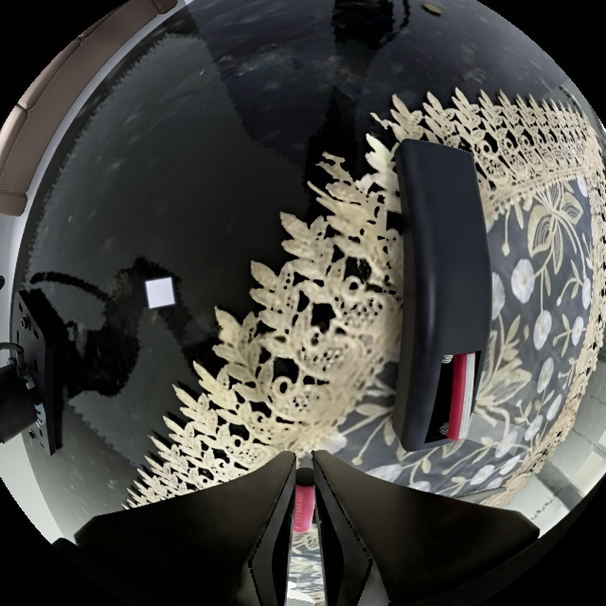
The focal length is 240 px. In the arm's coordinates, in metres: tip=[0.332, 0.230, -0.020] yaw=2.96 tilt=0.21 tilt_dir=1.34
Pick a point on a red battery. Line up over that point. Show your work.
Red battery: pixel (459, 373)
Spot straight below the gripper: (305, 410)
Gap right in the image ~ 0.069 m
Gap up in the image ~ 0.026 m
Image right, in the arm's axes = (cos(yaw), sin(yaw)) = (cos(2.96), sin(2.96)) = (-0.984, 0.181)
Image up, in the arm's axes = (-sin(yaw), cos(yaw)) = (-0.181, -0.984)
Move = gap right * image right + gap up * image up = 0.069 * (-0.984, 0.181) + 0.026 * (-0.181, -0.984) = (-0.073, -0.013) m
Goal = tip + move = (0.332, 0.230) + (-0.073, -0.013) = (0.259, 0.217) m
Distance to move = sqrt((-0.073)**2 + (-0.013)**2) = 0.074 m
Lined up before moving (within 0.02 m)? 0.074 >= 0.02, so no
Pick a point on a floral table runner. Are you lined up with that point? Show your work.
Floral table runner: pixel (543, 292)
Spot straight below the gripper: (305, 410)
Gap right in the image ~ 0.162 m
Gap up in the image ~ 0.062 m
Image right, in the arm's axes = (cos(yaw), sin(yaw)) = (cos(2.96), sin(2.96)) = (-0.984, 0.181)
Image up, in the arm's axes = (-sin(yaw), cos(yaw)) = (-0.181, -0.984)
Move = gap right * image right + gap up * image up = 0.162 * (-0.984, 0.181) + 0.062 * (-0.181, -0.984) = (-0.171, -0.032) m
Goal = tip + move = (0.332, 0.230) + (-0.171, -0.032) = (0.161, 0.198) m
Distance to move = sqrt((-0.171)**2 + (-0.032)**2) = 0.174 m
Lined up (within 0.02 m)? 0.174 >= 0.02, so no
